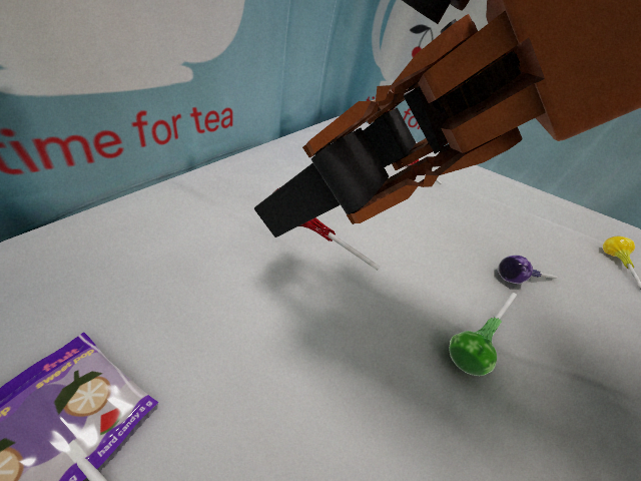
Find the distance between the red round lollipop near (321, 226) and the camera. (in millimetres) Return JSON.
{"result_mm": 152}

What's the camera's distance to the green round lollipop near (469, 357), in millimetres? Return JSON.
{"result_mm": 151}

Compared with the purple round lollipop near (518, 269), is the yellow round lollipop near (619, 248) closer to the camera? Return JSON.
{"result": false}

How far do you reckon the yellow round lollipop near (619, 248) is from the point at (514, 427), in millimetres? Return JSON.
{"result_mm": 315}

